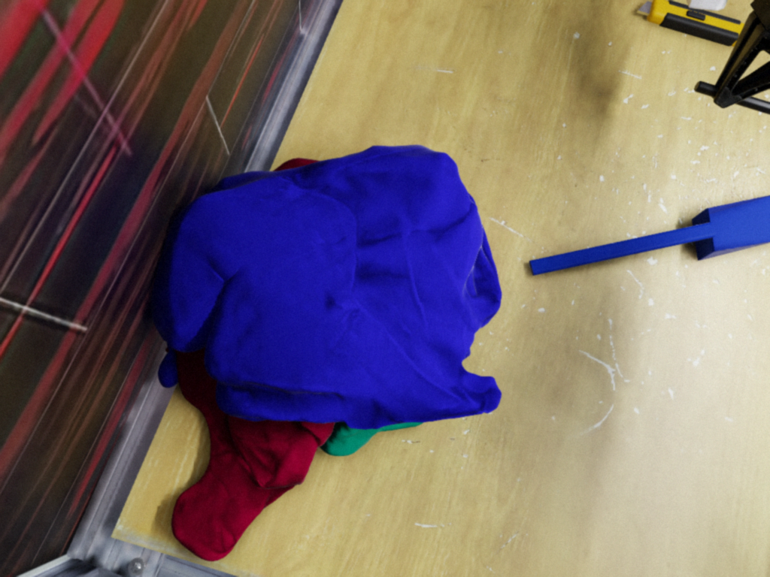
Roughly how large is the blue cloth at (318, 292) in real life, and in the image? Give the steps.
Actual size: about 33.7 cm
Opposite edges: (151, 310), (497, 274)
Size in pixels = sqrt((497 - 151)^2 + (310 - 274)^2) = 348 px
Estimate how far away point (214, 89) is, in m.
0.481
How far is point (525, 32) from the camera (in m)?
0.689
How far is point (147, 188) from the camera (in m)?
0.423
